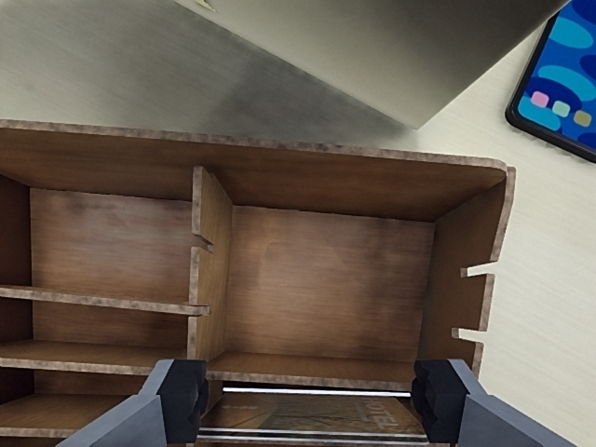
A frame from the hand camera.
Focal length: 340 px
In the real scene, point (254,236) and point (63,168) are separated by 82 mm, point to point.
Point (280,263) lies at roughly 164 mm from the camera.
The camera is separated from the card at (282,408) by 147 mm.
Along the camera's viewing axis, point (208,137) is 100 mm out.
